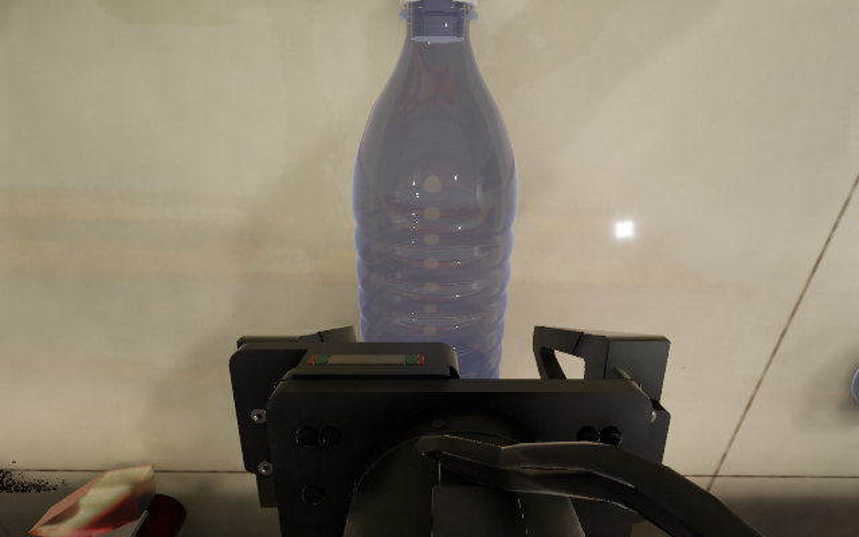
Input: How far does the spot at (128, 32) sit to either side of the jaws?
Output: 15.3 centimetres to the left, more or less.
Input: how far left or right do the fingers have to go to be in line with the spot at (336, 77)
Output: For the spot at (336, 77): 5.5 centimetres to the left.
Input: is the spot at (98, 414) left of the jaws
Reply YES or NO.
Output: YES
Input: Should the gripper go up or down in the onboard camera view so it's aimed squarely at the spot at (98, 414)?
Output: Down.
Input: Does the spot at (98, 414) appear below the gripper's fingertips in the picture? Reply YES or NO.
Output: YES.
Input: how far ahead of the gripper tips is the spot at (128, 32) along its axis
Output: 2.3 centimetres forward.
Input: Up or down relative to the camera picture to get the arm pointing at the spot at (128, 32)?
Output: Nudge it up.
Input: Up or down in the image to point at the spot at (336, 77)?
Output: Looks like up.
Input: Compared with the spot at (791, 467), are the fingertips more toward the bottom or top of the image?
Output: The fingertips are closer to the top edge than the spot at (791, 467).
